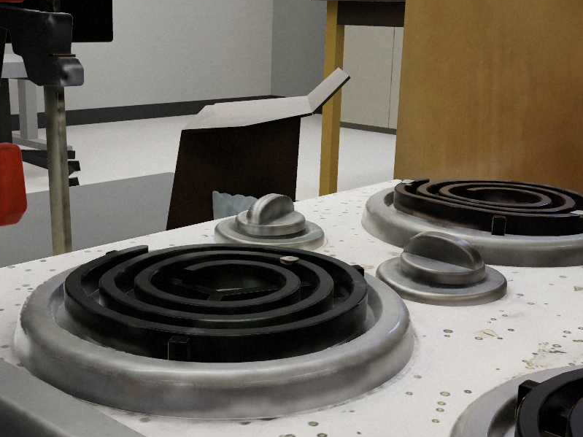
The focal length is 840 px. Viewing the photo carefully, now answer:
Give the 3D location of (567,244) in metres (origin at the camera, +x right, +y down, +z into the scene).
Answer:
(0.124, 0.012, 0.382)

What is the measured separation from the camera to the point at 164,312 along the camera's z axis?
254mm

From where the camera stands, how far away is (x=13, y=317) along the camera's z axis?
0.971 feet

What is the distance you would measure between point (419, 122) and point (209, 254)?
0.274 m

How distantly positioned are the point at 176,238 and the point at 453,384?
188 mm

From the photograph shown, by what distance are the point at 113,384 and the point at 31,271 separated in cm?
13.4

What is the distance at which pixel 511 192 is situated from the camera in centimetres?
45.7

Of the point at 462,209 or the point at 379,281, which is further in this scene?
the point at 462,209

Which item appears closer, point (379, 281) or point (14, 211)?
point (379, 281)

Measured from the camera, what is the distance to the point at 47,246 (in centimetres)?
157.0

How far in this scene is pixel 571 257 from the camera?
38.2cm

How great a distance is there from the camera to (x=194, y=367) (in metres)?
0.232

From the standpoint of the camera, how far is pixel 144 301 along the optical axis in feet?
0.896

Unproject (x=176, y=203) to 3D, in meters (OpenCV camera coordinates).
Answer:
(-0.141, -0.019, 1.031)

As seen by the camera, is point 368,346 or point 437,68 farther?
point 437,68

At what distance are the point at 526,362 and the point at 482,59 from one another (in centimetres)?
28.6

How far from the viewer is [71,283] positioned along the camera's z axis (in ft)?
0.907
